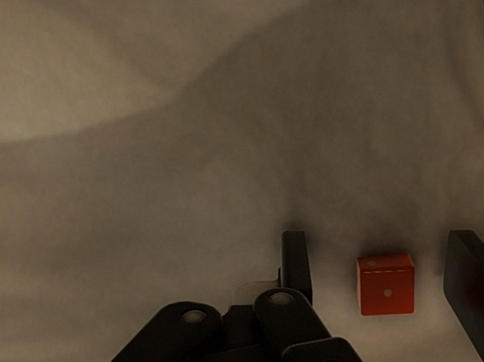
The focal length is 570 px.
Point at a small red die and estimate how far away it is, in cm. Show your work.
Position in the image: (390, 292)
Edges: (384, 255), (387, 314)
Size in the image = √((387 - 384)² + (314 - 255)²) = 59 px
Actual size ≈ 1.8 cm
Depth = focal length · actual size / size in the image = 570 · 1.8 / 59 = 17.4 cm
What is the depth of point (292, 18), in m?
0.16
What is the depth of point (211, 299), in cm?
18.8
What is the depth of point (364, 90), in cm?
16.4
